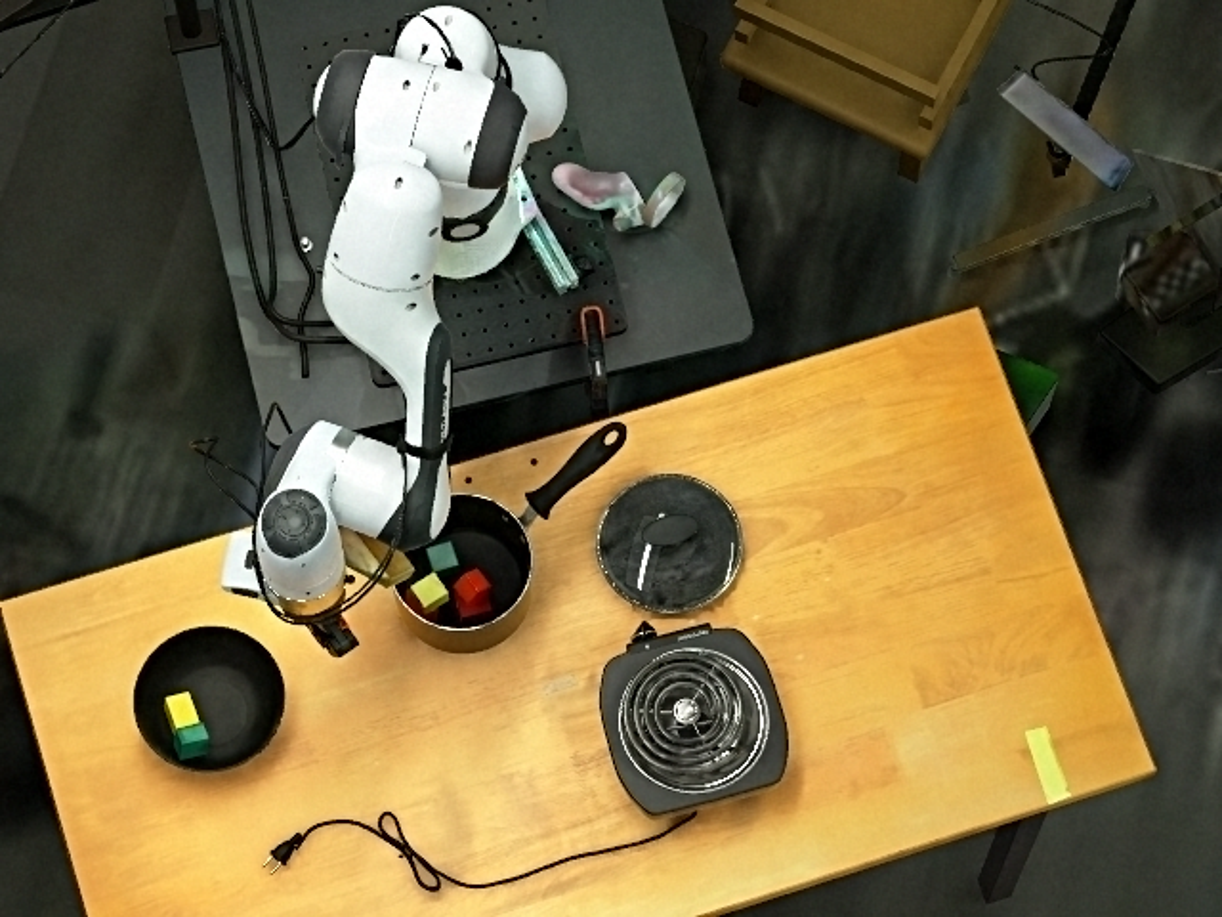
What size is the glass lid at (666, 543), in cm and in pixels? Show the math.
Physical span ≈ 17.0 cm
Edge pixels: (595, 543), (742, 543)
Span in the image = 742 - 595 = 147 px
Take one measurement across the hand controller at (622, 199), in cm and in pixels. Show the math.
Physical span ≈ 13.2 cm
Edge pixels: (567, 194), (675, 204)
Span in the image = √((675 - 567)² + (204 - 194)²) = 108 px
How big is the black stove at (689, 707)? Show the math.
Physical span ≈ 20.6 cm
Edge pixels: (671, 632), (715, 806)
Span in the image = √((715 - 671)² + (806 - 632)²) = 179 px
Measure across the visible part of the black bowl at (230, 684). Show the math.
Physical span ≈ 16.9 cm
Edge pixels: (133, 700), (284, 700)
Span in the image = 284 - 133 = 151 px
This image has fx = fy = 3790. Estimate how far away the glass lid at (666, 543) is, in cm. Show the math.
Distance from the camera = focal length · physical span / span in the image = 3790 · 17.0 / 147 = 438.3 cm
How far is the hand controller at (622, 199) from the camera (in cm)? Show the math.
Distance from the camera = focal length · physical span / span in the image = 3790 · 13.2 / 108 = 463.2 cm
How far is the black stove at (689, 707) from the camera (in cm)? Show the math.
Distance from the camera = focal length · physical span / span in the image = 3790 · 20.6 / 179 = 436.2 cm
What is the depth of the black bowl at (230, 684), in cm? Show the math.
Distance from the camera = focal length · physical span / span in the image = 3790 · 16.9 / 151 = 424.2 cm
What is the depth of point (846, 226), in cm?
532.4
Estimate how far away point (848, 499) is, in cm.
440.6
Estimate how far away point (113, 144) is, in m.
5.366
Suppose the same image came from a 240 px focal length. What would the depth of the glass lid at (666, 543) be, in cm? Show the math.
Distance from the camera = focal length · physical span / span in the image = 240 · 17.0 / 147 = 27.8 cm
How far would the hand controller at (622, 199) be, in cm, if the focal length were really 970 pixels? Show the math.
Distance from the camera = focal length · physical span / span in the image = 970 · 13.2 / 108 = 118.6 cm
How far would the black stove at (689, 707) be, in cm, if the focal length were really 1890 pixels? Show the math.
Distance from the camera = focal length · physical span / span in the image = 1890 · 20.6 / 179 = 217.5 cm
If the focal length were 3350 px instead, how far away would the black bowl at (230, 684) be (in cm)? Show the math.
Distance from the camera = focal length · physical span / span in the image = 3350 · 16.9 / 151 = 374.9 cm
